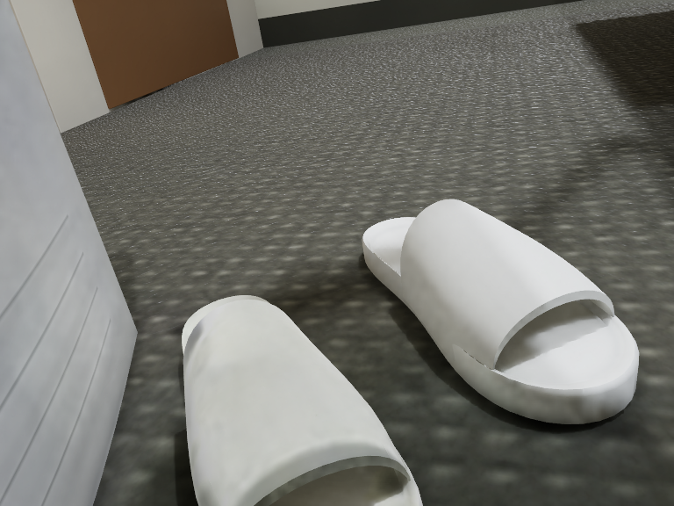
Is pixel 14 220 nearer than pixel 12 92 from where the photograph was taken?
Yes

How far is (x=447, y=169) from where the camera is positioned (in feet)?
2.22

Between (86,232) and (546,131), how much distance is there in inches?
24.11

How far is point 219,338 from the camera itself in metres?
0.29

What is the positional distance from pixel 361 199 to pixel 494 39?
1.19 m

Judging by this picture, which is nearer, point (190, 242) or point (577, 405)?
point (577, 405)

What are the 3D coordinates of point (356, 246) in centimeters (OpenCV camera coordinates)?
(1.9, -0.6, 52.7)

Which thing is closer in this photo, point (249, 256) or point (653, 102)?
point (249, 256)

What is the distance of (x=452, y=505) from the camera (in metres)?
0.26

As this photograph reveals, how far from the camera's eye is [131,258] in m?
0.59

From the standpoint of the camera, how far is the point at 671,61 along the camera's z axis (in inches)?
38.82

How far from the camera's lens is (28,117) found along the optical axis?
0.32 metres

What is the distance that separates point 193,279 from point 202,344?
237mm

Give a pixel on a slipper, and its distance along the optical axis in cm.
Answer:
(502, 299), 31.1 cm

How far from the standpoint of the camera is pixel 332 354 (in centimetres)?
38.2

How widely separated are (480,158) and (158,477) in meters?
0.54

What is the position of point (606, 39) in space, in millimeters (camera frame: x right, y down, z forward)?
(639, -504, 1284)

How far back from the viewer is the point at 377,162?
0.75 metres
